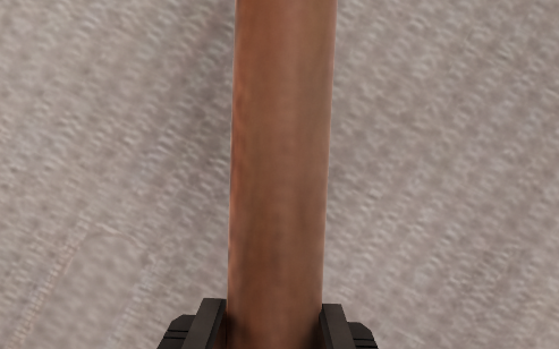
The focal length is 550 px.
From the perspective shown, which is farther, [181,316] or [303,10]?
[181,316]

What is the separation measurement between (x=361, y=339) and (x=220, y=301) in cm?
3.8

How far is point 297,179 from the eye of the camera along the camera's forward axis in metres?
0.130

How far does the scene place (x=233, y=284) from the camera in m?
0.139

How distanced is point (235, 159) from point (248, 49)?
0.026 m

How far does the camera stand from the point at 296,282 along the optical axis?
0.439ft

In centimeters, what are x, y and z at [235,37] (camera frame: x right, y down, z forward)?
(-1.1, -3.3, 13.3)

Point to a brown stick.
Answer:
[264, 40]

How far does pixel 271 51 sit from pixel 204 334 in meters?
0.066

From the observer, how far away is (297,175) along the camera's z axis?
13.0 centimetres

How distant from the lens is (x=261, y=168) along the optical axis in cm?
13.0

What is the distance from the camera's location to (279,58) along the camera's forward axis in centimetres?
12.6

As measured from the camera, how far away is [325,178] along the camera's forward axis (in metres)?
0.137

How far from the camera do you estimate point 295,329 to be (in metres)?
0.136

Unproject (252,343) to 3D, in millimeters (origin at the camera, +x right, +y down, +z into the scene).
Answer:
(-7, 42, 136)
